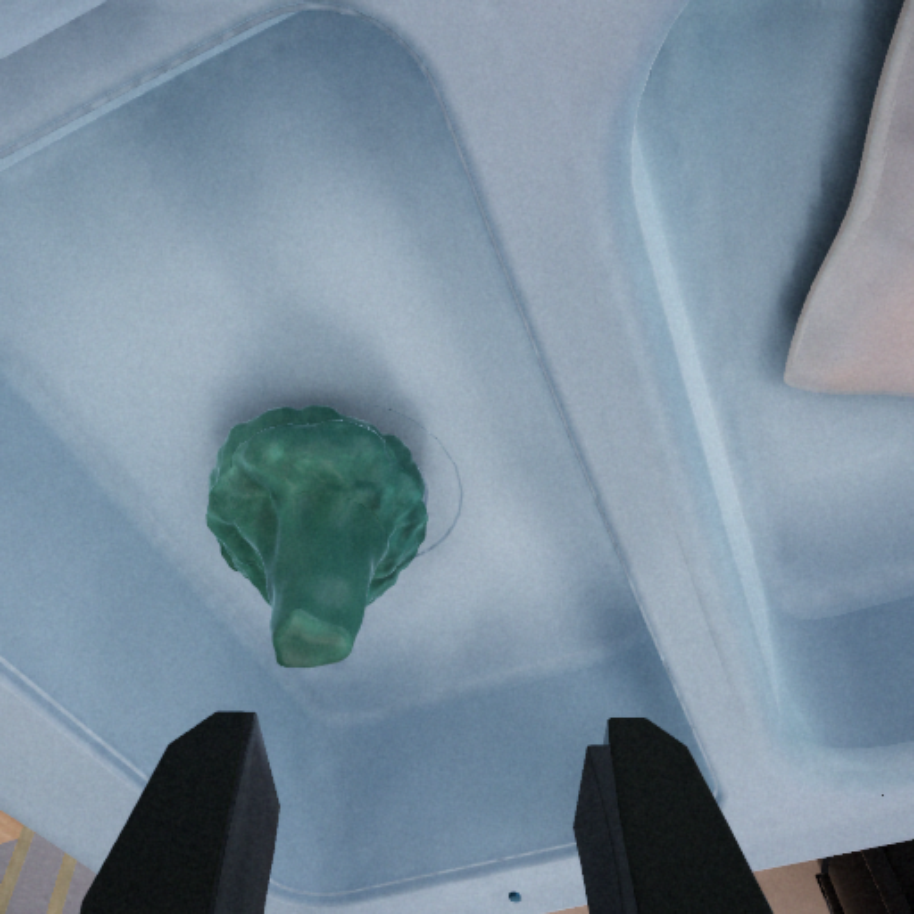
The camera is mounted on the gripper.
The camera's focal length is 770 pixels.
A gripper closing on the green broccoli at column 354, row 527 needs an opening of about 0.05 meters.
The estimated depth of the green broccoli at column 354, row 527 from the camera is 0.16 meters.
